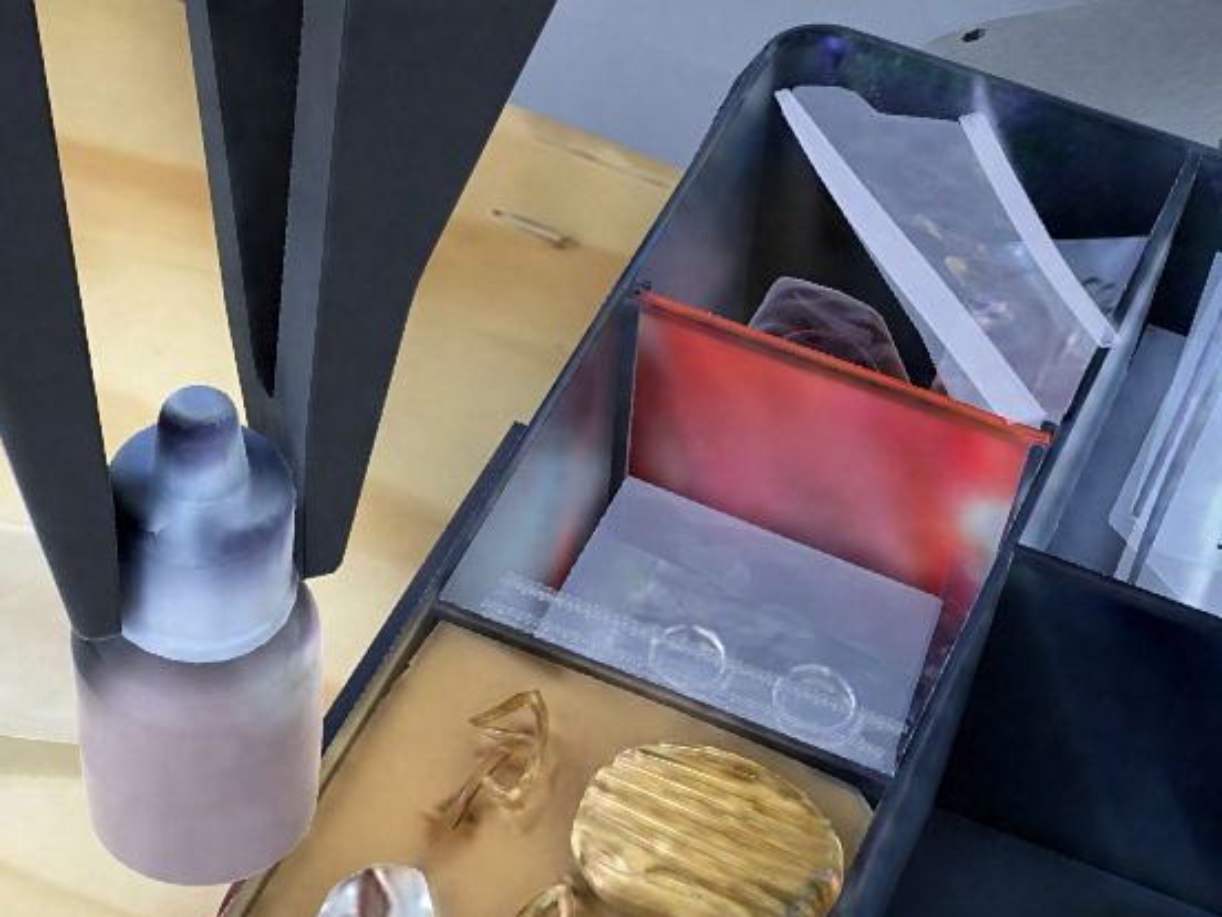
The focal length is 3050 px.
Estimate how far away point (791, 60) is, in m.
0.388
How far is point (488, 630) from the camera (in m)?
0.325
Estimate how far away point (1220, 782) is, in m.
0.346
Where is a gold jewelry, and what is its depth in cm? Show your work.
Position in the image: (665, 820)
Endpoints: (584, 797), (838, 892)
Apparent span = √((838 − 584)² + (892 − 797)²) = 271 px
Real span ≈ 2.7 cm
Distance = focal length × real span / apparent span = 3050 × 2.7 / 271 = 30.4 cm
